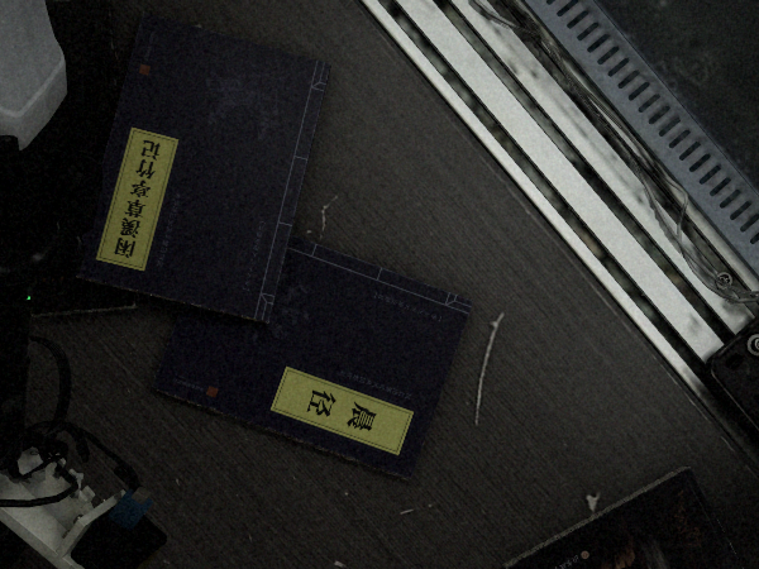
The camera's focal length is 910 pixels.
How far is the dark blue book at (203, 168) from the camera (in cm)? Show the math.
True span ≈ 18.4 cm
Edges: (170, 300), (236, 38)
Apparent span = sqrt((236 - 170)^2 + (300 - 38)^2) = 270 px
Distance = focal length * true span / apparent span = 910 * 18.4 / 270 = 62.0 cm
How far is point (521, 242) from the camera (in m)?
0.637
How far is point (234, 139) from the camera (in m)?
0.608
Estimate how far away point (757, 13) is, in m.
0.653
